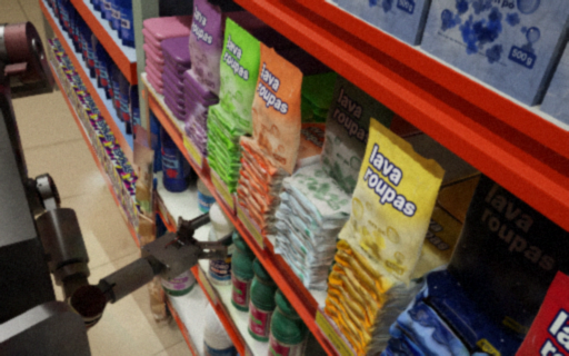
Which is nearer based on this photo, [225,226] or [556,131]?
[556,131]

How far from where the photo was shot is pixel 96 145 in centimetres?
228.2

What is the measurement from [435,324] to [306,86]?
0.59 meters

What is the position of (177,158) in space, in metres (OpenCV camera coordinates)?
(-0.300, -0.054, 1.432)

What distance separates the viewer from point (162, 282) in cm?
171.2

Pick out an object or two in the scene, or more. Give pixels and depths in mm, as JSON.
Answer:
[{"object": "yellow-orange bag", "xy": [358, 287], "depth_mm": 669}]

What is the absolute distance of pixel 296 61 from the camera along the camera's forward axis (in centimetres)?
113.2

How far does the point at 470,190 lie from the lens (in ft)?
2.56

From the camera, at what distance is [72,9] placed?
84.15 inches

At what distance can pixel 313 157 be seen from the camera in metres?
0.84

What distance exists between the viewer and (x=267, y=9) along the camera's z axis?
28.06 inches

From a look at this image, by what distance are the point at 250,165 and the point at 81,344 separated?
1.751 ft

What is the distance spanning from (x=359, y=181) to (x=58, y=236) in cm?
60.8

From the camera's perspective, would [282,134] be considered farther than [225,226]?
No

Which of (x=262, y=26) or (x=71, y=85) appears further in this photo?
(x=71, y=85)

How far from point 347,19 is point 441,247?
12.53 inches

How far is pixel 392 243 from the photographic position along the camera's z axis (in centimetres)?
59.7

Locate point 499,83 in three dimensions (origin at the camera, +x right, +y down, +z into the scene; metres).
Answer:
(0.178, -0.078, 0.424)
